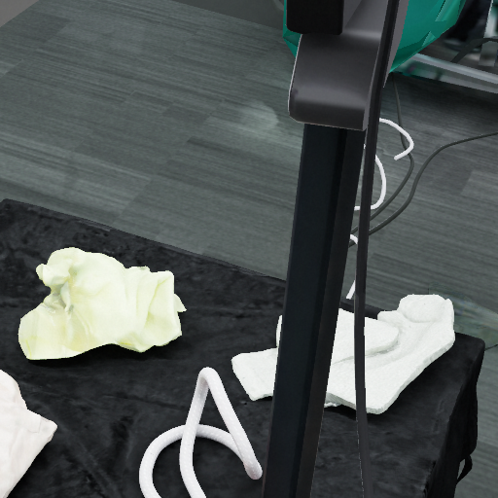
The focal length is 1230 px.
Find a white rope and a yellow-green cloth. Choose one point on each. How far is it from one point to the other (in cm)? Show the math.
White rope: at (202, 385), depth ≈ 117.3 cm
Yellow-green cloth: at (129, 303), depth ≈ 129.6 cm
Gap across the image ≈ 10.9 cm
Depth gap = 129.6 − 117.3 = 12.3 cm
Total distance = √(gap across the image² + depth gap²) = √(10.9² + 12.3²) = 16.4 cm
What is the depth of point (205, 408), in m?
1.255
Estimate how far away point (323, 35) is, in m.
0.498
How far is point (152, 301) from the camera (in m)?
1.301
